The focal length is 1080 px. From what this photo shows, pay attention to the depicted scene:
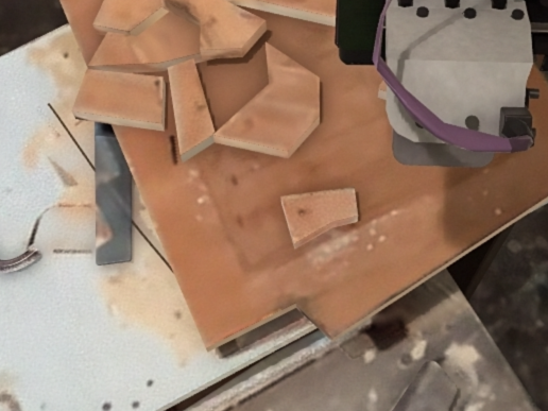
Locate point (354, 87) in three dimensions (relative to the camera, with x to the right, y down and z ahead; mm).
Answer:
(50, -74, 669)

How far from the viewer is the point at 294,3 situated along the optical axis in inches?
26.54

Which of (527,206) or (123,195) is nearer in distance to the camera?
(527,206)

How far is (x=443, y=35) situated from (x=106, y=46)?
290 millimetres

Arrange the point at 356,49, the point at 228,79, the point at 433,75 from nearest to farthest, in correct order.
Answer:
the point at 433,75 → the point at 356,49 → the point at 228,79

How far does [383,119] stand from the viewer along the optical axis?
66.2 centimetres

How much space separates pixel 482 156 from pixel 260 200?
229 mm

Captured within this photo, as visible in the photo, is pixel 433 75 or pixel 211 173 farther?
pixel 211 173

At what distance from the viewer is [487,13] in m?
0.45

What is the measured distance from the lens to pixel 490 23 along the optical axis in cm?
44.5

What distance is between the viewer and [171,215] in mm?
647

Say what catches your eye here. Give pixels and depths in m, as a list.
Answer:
- wooden offcut (256, 131): 0.648 m

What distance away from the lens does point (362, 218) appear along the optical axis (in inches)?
25.29

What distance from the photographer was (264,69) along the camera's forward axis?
675 millimetres

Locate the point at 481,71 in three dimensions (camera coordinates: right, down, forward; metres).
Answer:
(0.082, -0.053, 0.424)

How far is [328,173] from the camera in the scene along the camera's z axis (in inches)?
25.66

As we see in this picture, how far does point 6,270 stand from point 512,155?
0.32 m

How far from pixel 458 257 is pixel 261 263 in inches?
4.59
